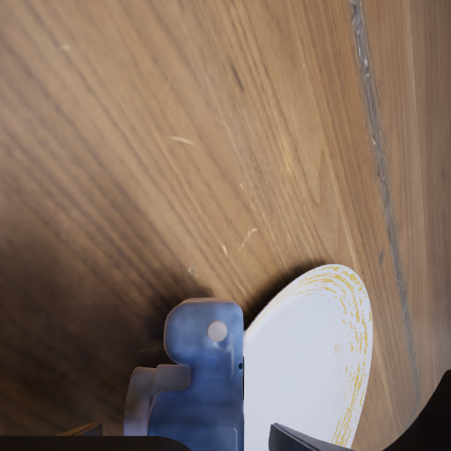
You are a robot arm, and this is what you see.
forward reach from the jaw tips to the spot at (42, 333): 0.8 cm
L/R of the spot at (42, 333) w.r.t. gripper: Left
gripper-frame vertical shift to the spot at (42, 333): Up by 4.2 cm
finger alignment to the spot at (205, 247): Right by 0.8 cm / up by 4.8 cm
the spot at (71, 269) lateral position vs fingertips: Left by 4.2 cm
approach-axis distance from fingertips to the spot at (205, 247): 6.7 cm
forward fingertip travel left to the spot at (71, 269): 2.0 cm
